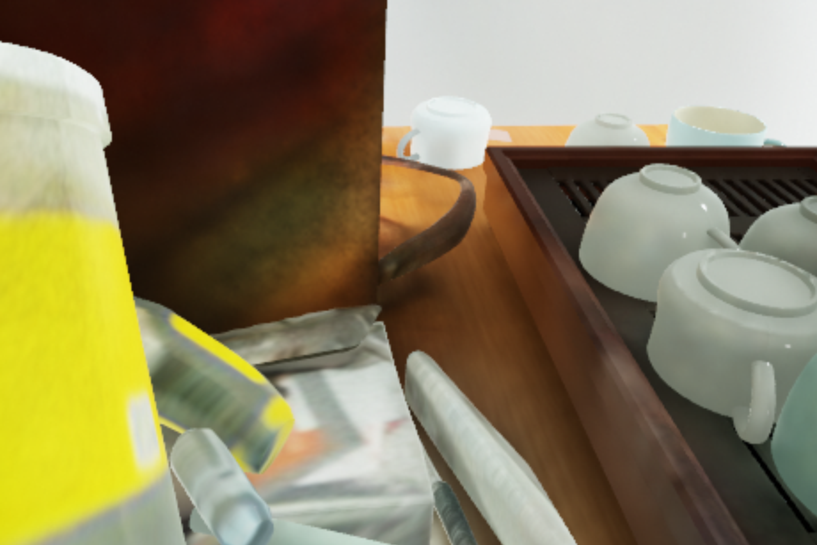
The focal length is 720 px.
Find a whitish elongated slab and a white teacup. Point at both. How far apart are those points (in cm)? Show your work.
Whitish elongated slab: at (478, 458), depth ≈ 25.8 cm
White teacup: at (705, 304), depth ≈ 25.1 cm
Offset across the image ≈ 9.6 cm
Depth offset = 25.8 - 25.1 = 0.7 cm
Distance = sqrt(offset across the image^2 + depth offset^2) = sqrt(9.6^2 + 0.7^2) = 9.6 cm
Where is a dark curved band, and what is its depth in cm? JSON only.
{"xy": [416, 256], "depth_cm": 38.5}
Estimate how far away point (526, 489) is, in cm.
24.2
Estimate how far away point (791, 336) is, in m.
0.237
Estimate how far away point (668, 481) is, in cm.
22.0
